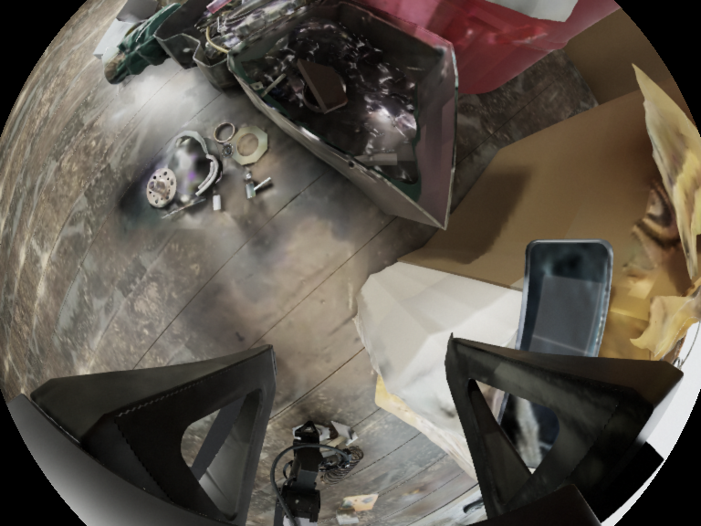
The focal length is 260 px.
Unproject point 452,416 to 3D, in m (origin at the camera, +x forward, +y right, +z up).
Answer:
(0.163, 0.079, -0.119)

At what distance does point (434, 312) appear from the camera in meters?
0.254

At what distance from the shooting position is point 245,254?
0.548m

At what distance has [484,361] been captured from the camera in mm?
60

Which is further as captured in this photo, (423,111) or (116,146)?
(116,146)

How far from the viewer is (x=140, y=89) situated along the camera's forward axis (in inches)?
17.71

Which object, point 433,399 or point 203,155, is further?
point 203,155

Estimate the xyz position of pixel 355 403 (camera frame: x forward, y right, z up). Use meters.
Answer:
(0.621, 0.014, -0.377)

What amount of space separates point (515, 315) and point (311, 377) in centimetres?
54.3

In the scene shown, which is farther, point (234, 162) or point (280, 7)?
point (234, 162)

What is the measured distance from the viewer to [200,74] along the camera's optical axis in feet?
1.563

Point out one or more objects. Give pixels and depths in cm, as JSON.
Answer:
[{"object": "smartphone", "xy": [573, 307], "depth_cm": 11.7}, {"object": "brown block", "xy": [326, 97], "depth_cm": 36.5}, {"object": "orange-tan flat sheet", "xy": [366, 500], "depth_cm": 67.7}, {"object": "dark coil spring", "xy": [354, 463], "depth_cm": 58.6}]

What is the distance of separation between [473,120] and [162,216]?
0.857 m

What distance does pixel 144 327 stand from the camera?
530mm

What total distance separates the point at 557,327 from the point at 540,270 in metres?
0.040

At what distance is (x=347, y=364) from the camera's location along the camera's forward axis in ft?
1.985

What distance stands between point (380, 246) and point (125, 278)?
691mm

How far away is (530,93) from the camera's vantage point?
0.591m
